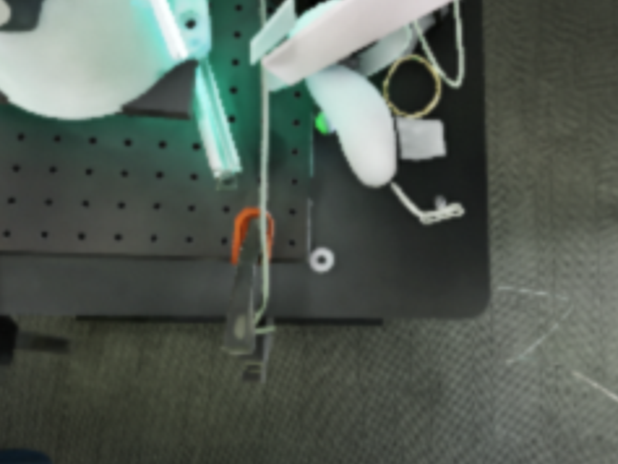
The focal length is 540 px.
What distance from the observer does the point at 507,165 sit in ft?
4.114

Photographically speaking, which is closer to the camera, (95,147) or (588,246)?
(95,147)

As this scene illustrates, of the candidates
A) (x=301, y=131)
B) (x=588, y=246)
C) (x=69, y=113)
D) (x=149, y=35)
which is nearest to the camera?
(x=149, y=35)

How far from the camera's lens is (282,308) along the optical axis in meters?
0.425

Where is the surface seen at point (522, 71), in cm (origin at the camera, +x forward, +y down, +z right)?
(131.7, -40.8, 55.2)

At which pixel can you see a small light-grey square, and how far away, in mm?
[423,144], 449 mm

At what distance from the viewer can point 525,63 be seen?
1.323 meters

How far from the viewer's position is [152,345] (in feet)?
3.849

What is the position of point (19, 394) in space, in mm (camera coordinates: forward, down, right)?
(1158, 327, -555)

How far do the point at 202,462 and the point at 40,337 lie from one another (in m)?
0.651

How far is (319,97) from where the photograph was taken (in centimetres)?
41.8

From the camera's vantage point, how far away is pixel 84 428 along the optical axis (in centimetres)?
113.6

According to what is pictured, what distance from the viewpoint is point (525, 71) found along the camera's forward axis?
1317 millimetres

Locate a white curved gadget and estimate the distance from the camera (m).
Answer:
(361, 108), 0.402 m

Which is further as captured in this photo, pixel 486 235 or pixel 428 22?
pixel 428 22

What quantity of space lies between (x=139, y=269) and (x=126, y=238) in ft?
0.084

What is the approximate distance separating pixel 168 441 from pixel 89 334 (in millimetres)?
273

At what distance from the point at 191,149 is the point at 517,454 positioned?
1001mm

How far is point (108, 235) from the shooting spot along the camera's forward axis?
432mm
